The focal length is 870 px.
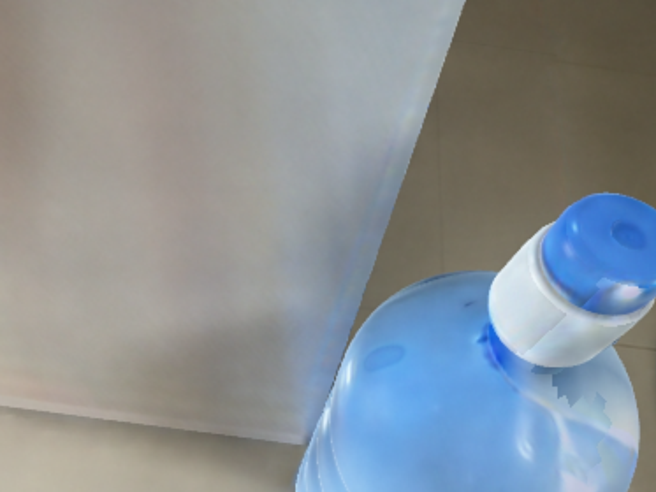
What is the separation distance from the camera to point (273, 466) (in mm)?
1038

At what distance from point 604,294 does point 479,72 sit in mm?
1007

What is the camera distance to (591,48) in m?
1.60

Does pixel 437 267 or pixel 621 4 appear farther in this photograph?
pixel 621 4

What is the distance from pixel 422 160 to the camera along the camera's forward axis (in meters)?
1.38

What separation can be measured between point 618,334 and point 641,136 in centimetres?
97.0

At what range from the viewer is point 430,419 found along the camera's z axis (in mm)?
689

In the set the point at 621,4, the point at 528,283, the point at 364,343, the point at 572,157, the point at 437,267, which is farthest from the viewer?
the point at 621,4

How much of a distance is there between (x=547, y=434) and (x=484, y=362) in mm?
73

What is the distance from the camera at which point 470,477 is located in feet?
2.21

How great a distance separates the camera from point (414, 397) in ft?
2.30

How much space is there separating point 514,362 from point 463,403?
51 millimetres

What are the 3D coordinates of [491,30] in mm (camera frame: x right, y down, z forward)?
(297, -392, 1593)

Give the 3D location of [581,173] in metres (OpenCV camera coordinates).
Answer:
(0.406, -0.117, 1.411)

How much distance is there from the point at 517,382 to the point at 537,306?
3.67 inches

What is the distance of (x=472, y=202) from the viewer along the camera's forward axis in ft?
4.39

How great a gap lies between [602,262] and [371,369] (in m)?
0.24

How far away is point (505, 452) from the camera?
2.206 feet

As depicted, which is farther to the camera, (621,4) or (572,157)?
(621,4)

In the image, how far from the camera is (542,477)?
0.67m

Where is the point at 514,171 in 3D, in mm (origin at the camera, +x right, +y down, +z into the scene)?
(296, -119, 1391)

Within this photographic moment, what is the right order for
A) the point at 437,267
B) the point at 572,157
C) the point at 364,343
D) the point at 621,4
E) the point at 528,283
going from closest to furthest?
the point at 528,283
the point at 364,343
the point at 437,267
the point at 572,157
the point at 621,4

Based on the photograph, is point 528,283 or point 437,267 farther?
point 437,267
